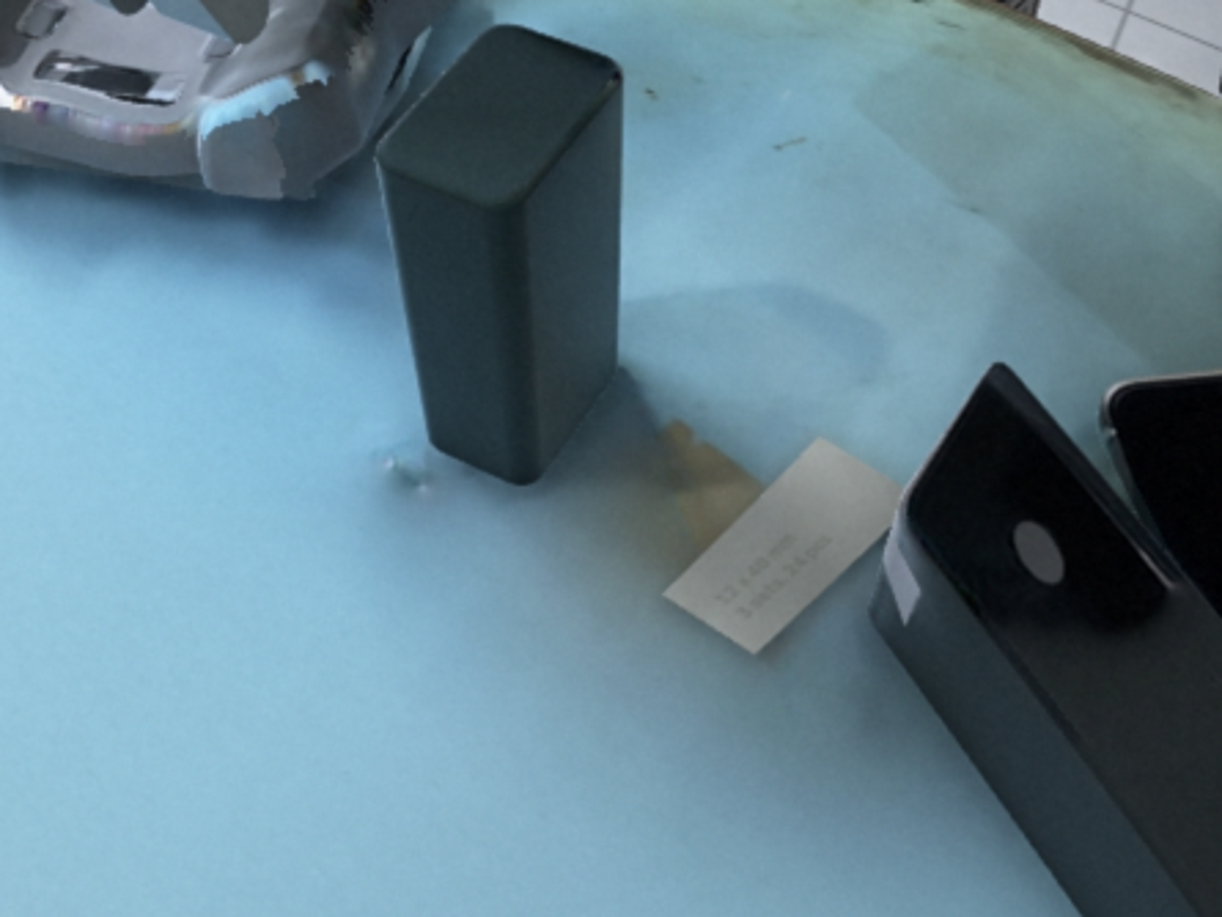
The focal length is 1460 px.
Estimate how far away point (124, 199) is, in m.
0.452
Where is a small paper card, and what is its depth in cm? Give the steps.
Position in the image: (767, 575)
Opposite edges: (749, 507), (829, 587)
Size in pixels = √((829 - 749)² + (587 - 507)²) = 113 px
True size ≈ 3.0 cm
Distance = focal length · true size / size in pixels = 1460 · 3.0 / 113 = 38.8 cm
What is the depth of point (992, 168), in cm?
44.7
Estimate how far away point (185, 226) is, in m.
0.444
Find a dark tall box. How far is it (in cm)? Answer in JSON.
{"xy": [512, 127], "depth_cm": 29.9}
